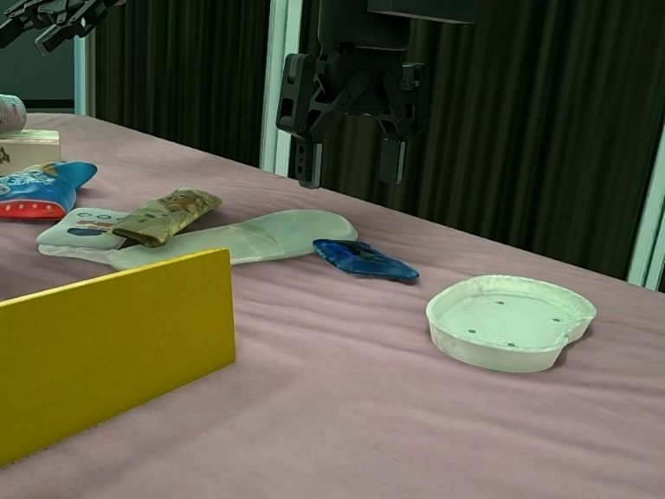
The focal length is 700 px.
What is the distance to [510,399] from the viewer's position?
0.449m

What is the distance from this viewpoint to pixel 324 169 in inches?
50.20

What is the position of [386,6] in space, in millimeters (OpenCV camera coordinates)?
(37, -167, 484)

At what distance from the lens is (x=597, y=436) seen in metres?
0.416

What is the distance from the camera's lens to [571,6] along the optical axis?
3.559 ft

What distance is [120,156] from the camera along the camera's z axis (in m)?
1.063

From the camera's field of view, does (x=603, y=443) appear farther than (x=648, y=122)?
No

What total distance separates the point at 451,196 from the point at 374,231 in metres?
0.453

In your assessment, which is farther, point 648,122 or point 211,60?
point 211,60

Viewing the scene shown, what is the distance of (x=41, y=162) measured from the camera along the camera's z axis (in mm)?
886

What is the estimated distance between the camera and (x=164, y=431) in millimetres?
376

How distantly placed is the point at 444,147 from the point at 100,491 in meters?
0.968

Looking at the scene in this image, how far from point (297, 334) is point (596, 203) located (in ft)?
2.610

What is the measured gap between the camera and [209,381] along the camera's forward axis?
0.433 metres

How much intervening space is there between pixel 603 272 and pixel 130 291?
969mm

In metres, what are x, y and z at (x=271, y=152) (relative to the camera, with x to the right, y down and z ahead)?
(-0.112, -0.179, 1.290)

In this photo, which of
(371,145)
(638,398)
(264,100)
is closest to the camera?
(638,398)
